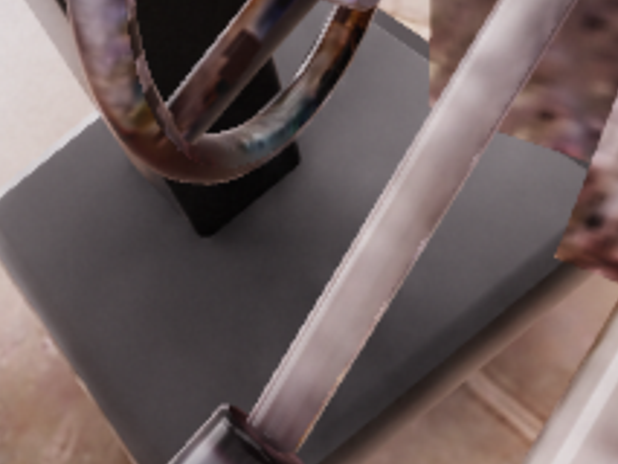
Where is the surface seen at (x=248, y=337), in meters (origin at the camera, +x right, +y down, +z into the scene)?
(-0.067, 0.113, 0.702)

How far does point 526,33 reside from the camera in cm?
12.0

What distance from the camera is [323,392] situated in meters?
0.120

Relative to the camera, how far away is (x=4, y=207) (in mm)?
838

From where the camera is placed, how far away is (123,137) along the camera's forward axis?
0.178 m

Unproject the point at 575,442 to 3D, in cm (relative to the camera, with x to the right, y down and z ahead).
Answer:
(3.1, 2.6, 8.5)

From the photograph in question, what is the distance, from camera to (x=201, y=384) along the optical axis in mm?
684

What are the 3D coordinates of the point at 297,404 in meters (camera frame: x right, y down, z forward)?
(-0.003, 0.031, 0.119)

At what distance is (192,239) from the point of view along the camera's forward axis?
77.1 centimetres

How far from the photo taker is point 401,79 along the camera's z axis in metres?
0.832

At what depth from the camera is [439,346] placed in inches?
26.64

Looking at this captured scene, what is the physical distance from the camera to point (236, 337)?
70.4 cm
